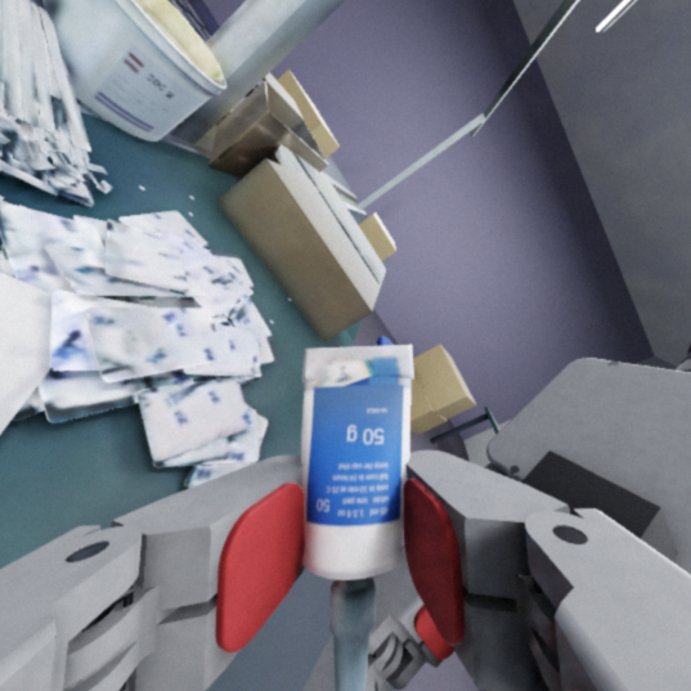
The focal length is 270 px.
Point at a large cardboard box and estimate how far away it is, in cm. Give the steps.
Pixel: (303, 265)
Edge pixels: (248, 172), (362, 318)
Apparent span = √((362 − 248)² + (318 − 172)²) = 185 px
Actual span ≈ 24.8 cm
Depth = focal length × actual span / apparent span = 270 × 24.8 / 185 = 36.2 cm
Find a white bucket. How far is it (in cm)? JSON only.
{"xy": [139, 94], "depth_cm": 25.8}
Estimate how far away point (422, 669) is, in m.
1.196
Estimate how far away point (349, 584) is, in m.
0.082
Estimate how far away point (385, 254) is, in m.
1.411
